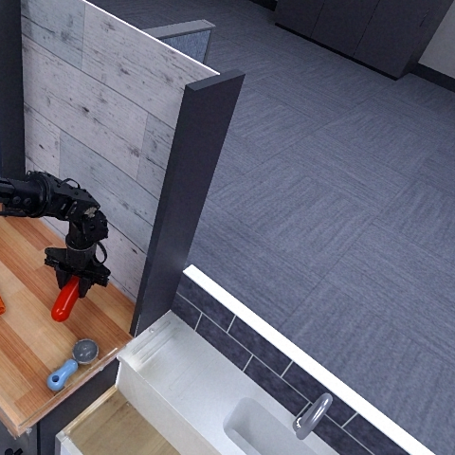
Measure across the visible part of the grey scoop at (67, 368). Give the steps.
Real size ≈ 8.7 cm
Opposite edges: (49, 387), (94, 342)
Size in pixels = √((94 - 49)² + (387 - 342)²) = 64 px
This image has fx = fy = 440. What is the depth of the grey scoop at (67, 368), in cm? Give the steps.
Depth = focal length × real size / size in pixels = 440 × 8.7 / 64 = 59.8 cm
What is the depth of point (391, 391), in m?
1.423
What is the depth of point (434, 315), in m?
1.725
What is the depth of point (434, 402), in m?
1.425
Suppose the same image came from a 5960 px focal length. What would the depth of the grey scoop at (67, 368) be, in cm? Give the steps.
Depth = focal length × real size / size in pixels = 5960 × 8.7 / 64 = 810.2 cm
